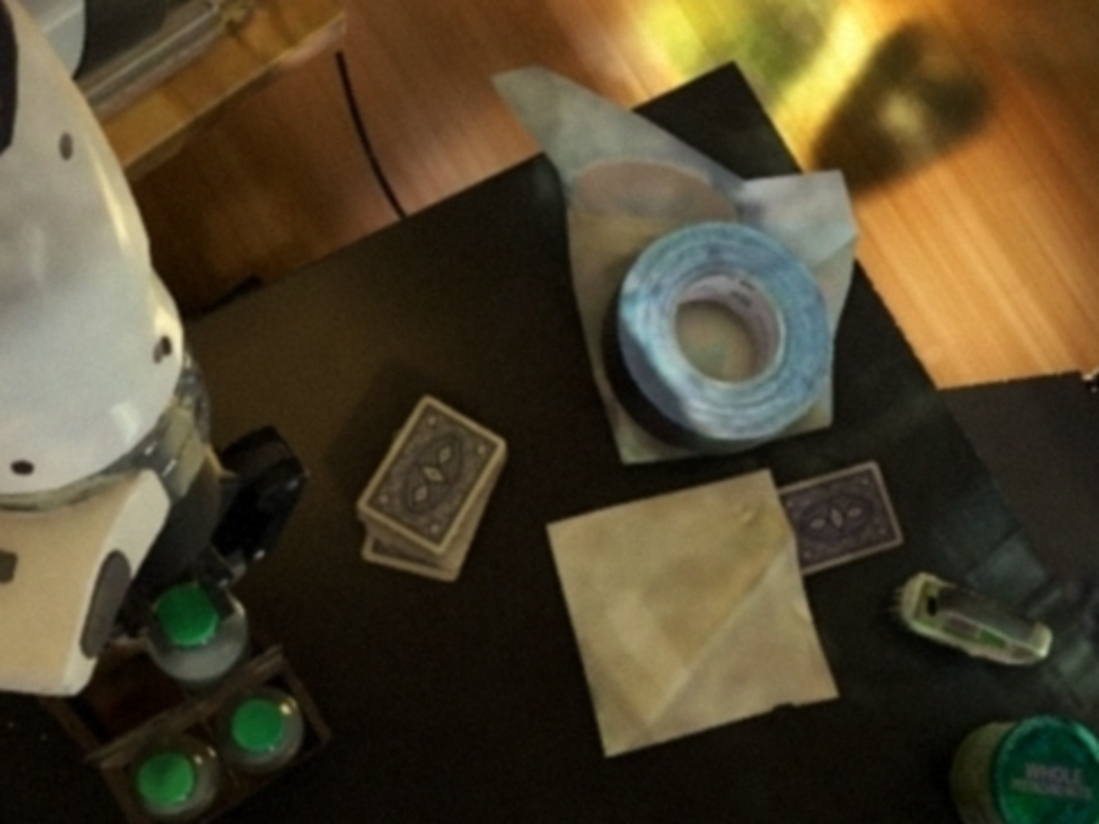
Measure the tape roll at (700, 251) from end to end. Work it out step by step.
Actual span ≈ 16.0 cm
Edges: (634, 421), (796, 259)
Apparent span = √((796 - 634)² + (421 - 259)²) = 229 px
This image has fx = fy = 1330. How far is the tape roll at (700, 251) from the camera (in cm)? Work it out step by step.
Depth = focal length · actual span / apparent span = 1330 · 16.0 / 229 = 92.9 cm
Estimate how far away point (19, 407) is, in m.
0.33
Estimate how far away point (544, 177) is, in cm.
94.3
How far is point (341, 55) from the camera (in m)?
1.73
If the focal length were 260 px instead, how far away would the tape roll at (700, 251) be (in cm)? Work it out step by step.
Depth = focal length · actual span / apparent span = 260 · 16.0 / 229 = 18.2 cm
